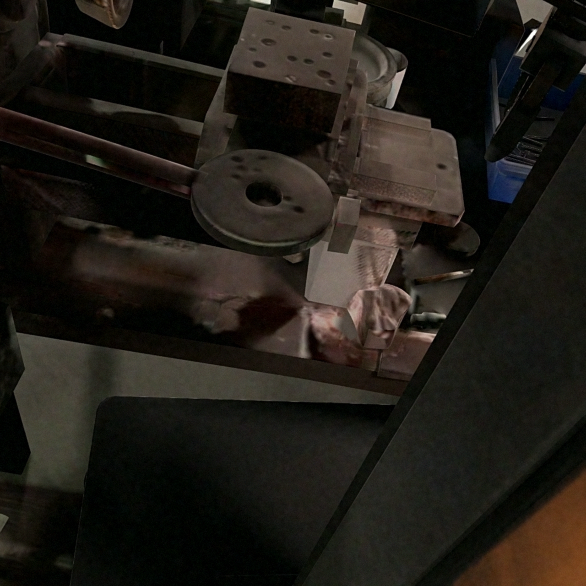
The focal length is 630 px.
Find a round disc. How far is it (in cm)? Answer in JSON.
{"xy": [454, 236], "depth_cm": 76.9}
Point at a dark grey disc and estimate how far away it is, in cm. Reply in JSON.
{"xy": [233, 194], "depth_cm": 43.6}
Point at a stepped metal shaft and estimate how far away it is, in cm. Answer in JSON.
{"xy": [431, 323], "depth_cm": 66.7}
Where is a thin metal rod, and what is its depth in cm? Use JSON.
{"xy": [457, 273], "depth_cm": 73.6}
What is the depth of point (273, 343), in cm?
63.3
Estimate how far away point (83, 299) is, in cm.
62.7
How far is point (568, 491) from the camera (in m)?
0.191
